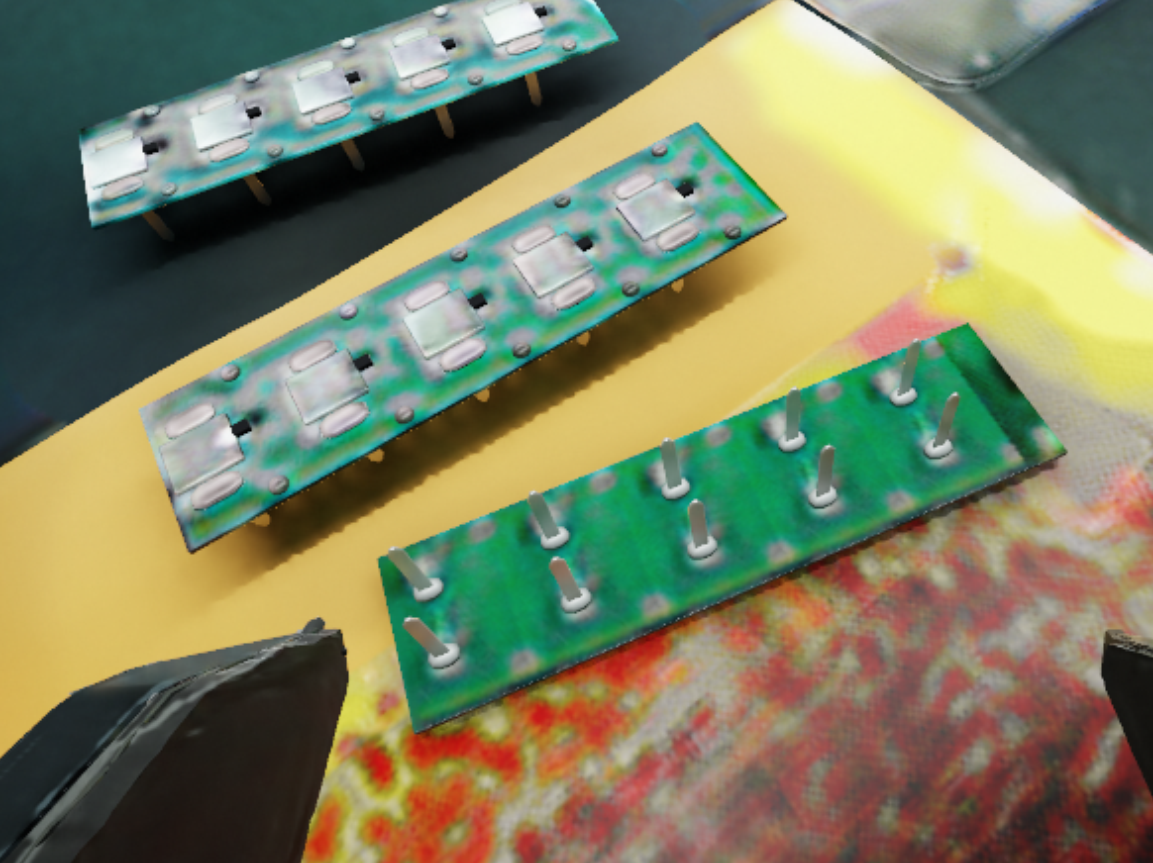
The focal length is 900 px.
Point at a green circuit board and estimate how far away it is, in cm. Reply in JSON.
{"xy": [654, 567], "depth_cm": 19.7}
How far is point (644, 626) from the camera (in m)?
0.190
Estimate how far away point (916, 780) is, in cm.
17.4
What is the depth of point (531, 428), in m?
0.227
